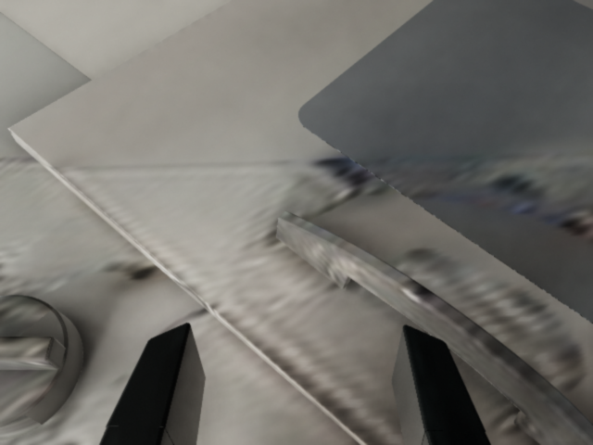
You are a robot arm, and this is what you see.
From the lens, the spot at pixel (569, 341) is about 6.2 inches away.
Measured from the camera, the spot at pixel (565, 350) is 6.2 inches away.
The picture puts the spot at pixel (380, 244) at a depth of 6.8 inches.
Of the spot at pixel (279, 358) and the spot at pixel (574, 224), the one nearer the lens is the spot at pixel (279, 358).
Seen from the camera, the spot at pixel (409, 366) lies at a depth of 4.2 inches.
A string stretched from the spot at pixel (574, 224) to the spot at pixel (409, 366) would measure 4.8 inches.
